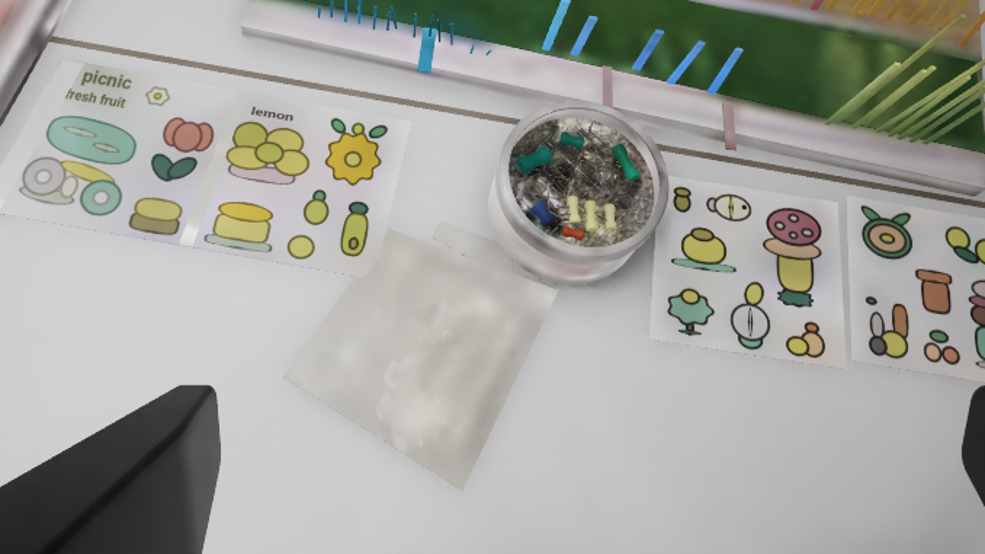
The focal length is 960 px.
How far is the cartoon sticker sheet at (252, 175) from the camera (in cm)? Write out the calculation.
True size ≈ 14.3 cm
Endpoints: (17, 133), (392, 201)
Size in pixels = √((392 - 17)² + (201 - 133)²) = 381 px
Depth = focal length · true size / size in pixels = 960 · 14.3 / 381 = 36.0 cm
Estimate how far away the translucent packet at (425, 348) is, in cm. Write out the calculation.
True size ≈ 8.4 cm
Endpoints: (372, 434), (493, 241)
Size in pixels = √((493 - 372)² + (434 - 241)²) = 228 px
Depth = focal length · true size / size in pixels = 960 · 8.4 / 228 = 35.4 cm
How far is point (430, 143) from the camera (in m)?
0.379
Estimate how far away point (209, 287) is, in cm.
34.8
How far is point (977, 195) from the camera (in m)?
0.391
